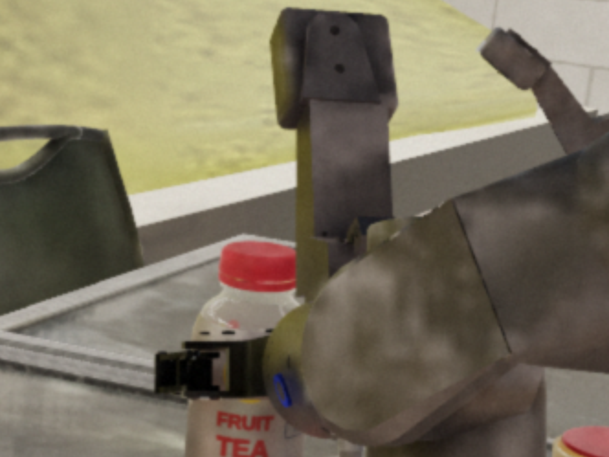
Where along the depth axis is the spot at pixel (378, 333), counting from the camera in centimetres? 49.3 cm
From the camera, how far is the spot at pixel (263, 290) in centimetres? 76.7 cm
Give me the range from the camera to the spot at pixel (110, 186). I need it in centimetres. 216.3 cm
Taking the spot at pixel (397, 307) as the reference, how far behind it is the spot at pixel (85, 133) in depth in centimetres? 164.1 cm
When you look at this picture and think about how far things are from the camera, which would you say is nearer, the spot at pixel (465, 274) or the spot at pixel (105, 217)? The spot at pixel (465, 274)
